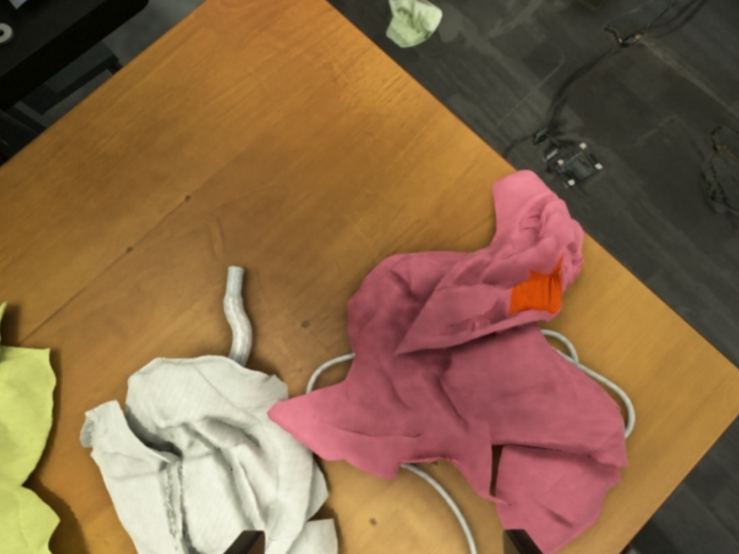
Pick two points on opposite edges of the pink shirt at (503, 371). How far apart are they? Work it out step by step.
Physical span ~ 22.5 cm
Endpoints: (369, 273), (627, 461)
Span in pixels = sqrt((627 - 369)**2 + (461 - 273)**2) = 319 px
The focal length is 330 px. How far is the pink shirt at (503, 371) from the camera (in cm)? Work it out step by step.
Depth = focal length * physical span / span in pixels = 330 * 22.5 / 319 = 23.3 cm
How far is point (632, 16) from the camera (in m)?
1.273
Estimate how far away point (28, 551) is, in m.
0.235
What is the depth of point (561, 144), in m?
1.203
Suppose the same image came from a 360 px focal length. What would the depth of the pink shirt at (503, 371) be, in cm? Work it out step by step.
Depth = focal length * physical span / span in pixels = 360 * 22.5 / 319 = 25.4 cm
